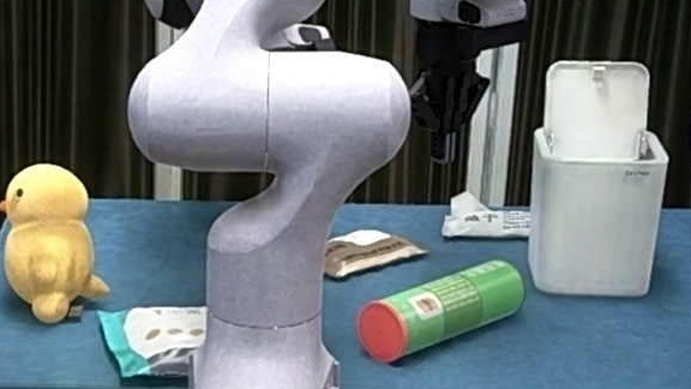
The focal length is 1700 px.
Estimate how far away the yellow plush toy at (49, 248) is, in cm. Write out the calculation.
Real size ≈ 17.6 cm
Opposite edges: (30, 167), (65, 314)
Apparent size = sqrt((65 - 30)^2 + (314 - 167)^2) = 151 px
Depth = focal length * real size / apparent size = 1700 * 17.6 / 151 = 198.1 cm
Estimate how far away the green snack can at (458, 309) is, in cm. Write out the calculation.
Real size ≈ 6.5 cm
Opposite edges: (446, 277), (467, 331)
Apparent size = sqrt((467 - 446)^2 + (331 - 277)^2) = 58 px
Depth = focal length * real size / apparent size = 1700 * 6.5 / 58 = 190.5 cm
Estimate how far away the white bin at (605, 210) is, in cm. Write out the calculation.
Real size ≈ 28.3 cm
Opposite edges: (593, 295), (605, 62)
Apparent size = sqrt((605 - 593)^2 + (295 - 62)^2) = 233 px
Depth = focal length * real size / apparent size = 1700 * 28.3 / 233 = 206.5 cm
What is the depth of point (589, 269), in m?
2.00
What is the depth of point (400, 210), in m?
2.31
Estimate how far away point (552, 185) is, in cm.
197.6
